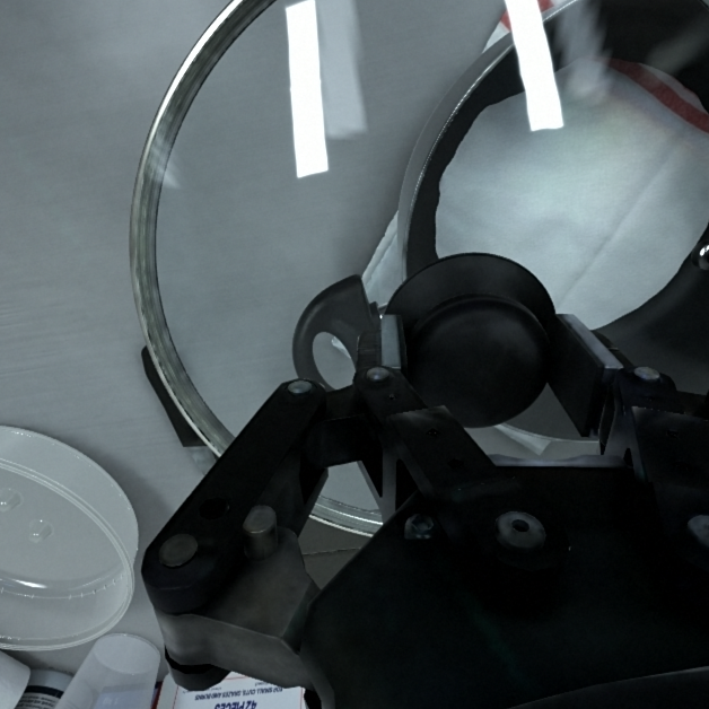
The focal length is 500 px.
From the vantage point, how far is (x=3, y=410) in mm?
447

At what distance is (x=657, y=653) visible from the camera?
0.203 ft

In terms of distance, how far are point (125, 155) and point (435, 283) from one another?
0.936 ft

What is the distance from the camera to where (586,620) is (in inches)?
2.59

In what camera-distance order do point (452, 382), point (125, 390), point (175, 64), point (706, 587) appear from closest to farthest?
point (706, 587), point (452, 382), point (175, 64), point (125, 390)

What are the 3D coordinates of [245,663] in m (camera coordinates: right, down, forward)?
(-0.016, 0.046, 0.075)

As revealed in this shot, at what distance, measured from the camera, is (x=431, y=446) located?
8.9 cm

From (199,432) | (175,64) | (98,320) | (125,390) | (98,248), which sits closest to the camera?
(199,432)

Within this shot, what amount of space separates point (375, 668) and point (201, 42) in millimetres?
166

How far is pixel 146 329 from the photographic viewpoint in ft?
0.65

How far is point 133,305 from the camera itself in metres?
0.40

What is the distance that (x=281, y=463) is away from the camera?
94 millimetres

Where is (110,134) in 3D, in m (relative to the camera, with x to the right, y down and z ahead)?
(-0.165, -0.148, 0.340)

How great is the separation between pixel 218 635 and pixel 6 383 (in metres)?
0.46

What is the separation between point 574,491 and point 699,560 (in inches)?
0.94

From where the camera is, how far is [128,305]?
0.40 m

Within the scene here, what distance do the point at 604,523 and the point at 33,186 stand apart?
0.41 metres

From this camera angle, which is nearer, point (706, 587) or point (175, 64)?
point (706, 587)

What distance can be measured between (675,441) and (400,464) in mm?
49

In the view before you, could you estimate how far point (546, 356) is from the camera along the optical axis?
0.15 metres

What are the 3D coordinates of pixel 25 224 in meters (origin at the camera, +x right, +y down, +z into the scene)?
(-0.242, -0.096, 0.369)

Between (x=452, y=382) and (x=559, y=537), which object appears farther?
(x=452, y=382)

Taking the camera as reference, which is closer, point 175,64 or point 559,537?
point 559,537
